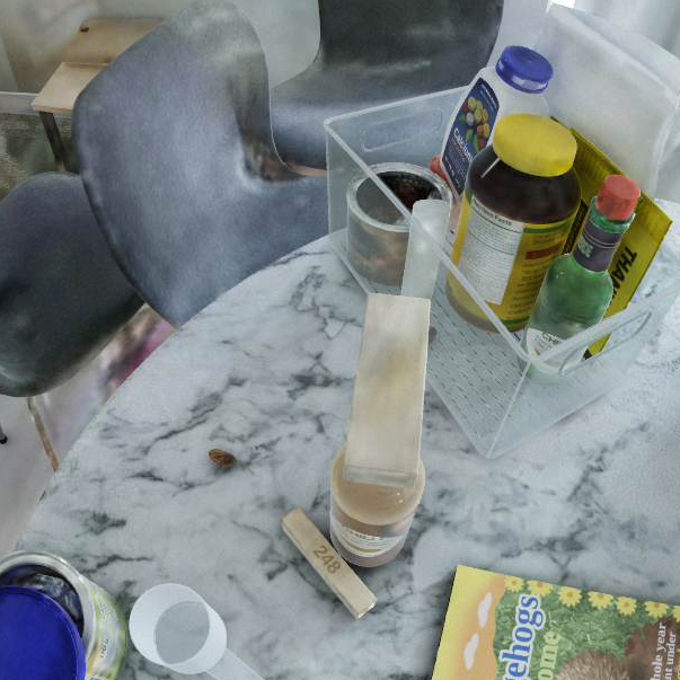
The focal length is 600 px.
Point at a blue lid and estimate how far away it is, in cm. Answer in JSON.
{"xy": [8, 664], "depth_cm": 25.5}
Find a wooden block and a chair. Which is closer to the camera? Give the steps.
Wooden block: pixel (386, 323), depth ≈ 22.9 cm
Chair: pixel (42, 324), depth ≈ 84.7 cm
Comparison: 22.9 < 84.7
Closer to the camera: wooden block
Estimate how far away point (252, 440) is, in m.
0.411
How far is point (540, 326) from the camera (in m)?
0.401
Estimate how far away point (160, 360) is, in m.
0.447
